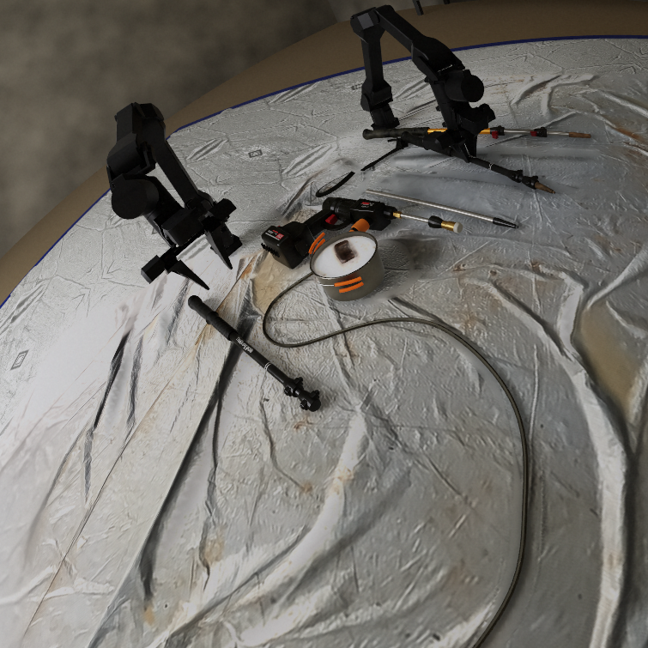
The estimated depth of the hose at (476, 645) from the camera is 33 centimeters.
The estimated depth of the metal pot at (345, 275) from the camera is 70 centimeters.
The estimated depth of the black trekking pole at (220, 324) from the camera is 81 centimeters.
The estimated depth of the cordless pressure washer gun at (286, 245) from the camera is 85 centimeters.
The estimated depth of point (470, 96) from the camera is 72 centimeters.
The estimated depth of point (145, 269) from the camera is 62 centimeters.
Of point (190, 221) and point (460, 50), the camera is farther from point (460, 50).
